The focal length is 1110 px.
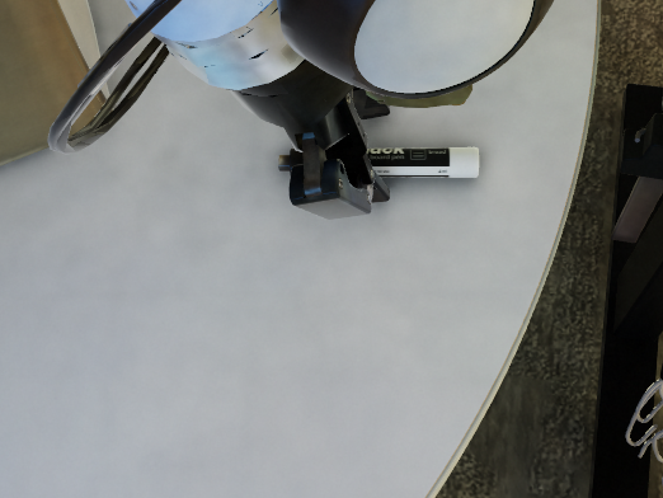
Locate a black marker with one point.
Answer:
(424,156)

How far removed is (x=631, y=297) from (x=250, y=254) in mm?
682

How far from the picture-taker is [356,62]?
0.37 meters

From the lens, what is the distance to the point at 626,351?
1314mm

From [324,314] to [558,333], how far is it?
31.31 inches

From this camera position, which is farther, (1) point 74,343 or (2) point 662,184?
(2) point 662,184

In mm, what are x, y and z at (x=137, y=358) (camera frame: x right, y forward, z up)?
(-114, 651, -65)

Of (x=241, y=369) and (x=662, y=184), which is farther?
(x=662, y=184)

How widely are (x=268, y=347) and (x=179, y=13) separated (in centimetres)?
24.6

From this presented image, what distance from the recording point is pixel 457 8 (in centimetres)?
35.4

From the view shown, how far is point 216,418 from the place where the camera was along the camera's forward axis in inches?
25.05

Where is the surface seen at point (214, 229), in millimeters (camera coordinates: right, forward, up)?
(-72, 680, 12)

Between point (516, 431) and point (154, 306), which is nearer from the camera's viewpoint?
point (154, 306)

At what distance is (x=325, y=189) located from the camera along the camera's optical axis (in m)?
0.57

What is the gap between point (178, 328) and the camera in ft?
2.16

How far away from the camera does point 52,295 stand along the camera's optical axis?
66.9 centimetres

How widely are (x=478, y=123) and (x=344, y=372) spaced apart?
182 millimetres

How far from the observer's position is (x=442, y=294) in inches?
25.92
